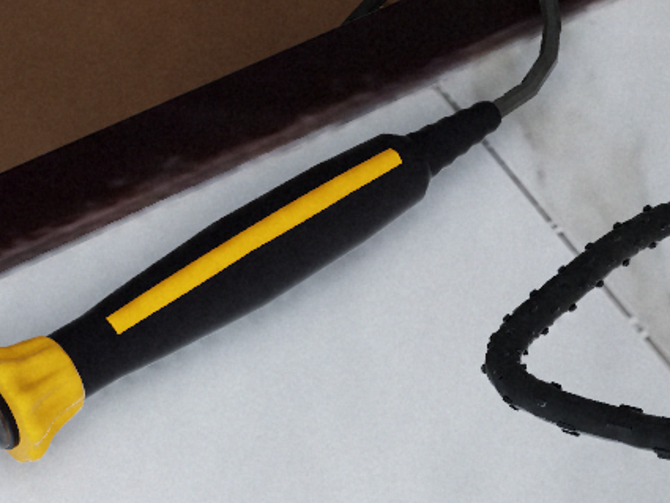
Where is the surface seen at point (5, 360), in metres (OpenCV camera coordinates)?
(-0.073, 0.024, 0.620)

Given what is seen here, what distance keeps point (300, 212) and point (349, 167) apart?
0.02m

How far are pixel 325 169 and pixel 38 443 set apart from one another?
98 millimetres

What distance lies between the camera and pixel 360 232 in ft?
2.17

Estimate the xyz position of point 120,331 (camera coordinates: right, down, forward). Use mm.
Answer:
(-48, 18, 630)

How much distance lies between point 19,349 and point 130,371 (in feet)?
0.09

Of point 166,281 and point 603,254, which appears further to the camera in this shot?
point 166,281

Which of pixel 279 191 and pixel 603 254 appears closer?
pixel 603 254

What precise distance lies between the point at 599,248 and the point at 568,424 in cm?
4.4

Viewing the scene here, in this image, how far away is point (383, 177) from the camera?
2.174 feet

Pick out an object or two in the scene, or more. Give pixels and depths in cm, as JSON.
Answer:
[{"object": "black cord", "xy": [528, 82], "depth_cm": 69.0}]

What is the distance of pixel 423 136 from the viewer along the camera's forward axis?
0.68 m

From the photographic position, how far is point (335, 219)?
655mm

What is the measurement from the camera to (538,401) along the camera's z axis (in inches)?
20.13

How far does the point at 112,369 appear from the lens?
63.1cm

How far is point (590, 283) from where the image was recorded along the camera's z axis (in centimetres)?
53.5

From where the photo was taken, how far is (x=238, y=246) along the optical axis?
64.3 cm
